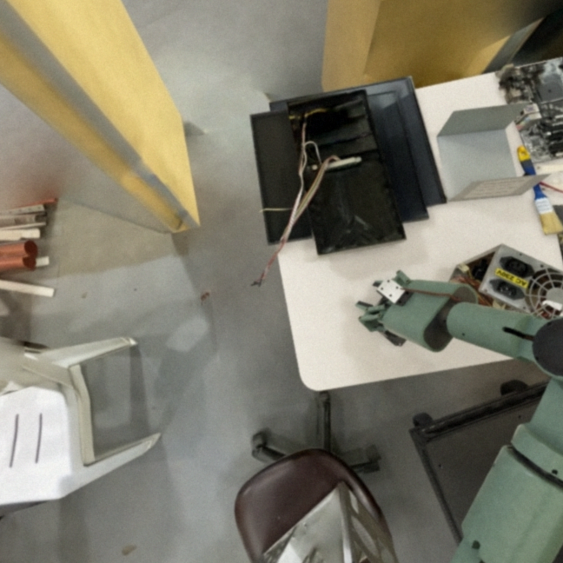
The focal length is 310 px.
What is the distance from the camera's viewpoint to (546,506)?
0.277 m

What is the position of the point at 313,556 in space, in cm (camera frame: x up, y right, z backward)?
(-71.7, 8.3, -86.0)

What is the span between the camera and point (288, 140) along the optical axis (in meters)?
0.680

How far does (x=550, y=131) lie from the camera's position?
651 millimetres

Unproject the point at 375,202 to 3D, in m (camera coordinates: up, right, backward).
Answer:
(0.162, 0.188, -0.620)

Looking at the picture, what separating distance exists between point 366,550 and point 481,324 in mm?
591

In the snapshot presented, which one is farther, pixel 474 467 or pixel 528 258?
pixel 474 467

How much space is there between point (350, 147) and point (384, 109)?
141 millimetres

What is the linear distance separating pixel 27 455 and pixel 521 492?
1119mm

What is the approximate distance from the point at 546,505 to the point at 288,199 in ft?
1.855

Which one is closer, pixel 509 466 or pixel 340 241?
pixel 509 466

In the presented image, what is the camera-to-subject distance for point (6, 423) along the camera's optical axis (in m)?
0.898

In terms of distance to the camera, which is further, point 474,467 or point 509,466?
point 474,467

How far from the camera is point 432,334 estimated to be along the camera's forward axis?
1.341ft

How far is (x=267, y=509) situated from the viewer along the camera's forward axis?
89.3 cm

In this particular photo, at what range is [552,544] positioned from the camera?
27.8cm

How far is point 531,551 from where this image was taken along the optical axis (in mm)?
281
